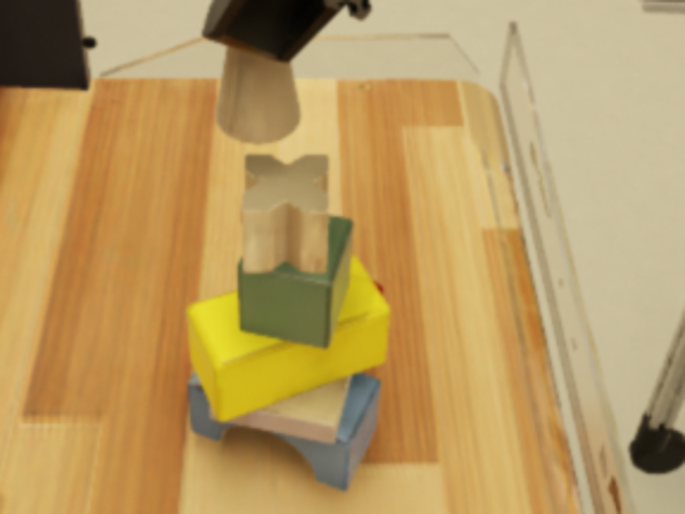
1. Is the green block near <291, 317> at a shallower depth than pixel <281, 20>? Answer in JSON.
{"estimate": false}
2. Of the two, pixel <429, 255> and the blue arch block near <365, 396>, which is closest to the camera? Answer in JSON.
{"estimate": "blue arch block near <365, 396>"}
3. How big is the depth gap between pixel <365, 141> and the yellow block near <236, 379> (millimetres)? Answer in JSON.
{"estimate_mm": 171}
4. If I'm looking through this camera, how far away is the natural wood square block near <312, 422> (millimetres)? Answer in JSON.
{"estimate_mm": 357}
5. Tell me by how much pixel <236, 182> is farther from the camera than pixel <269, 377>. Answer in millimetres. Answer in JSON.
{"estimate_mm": 142}
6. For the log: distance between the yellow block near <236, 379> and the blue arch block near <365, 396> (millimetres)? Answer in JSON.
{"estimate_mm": 55}
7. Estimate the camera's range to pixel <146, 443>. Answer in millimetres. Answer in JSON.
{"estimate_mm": 396}
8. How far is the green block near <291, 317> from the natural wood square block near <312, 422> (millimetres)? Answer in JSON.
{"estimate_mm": 44}
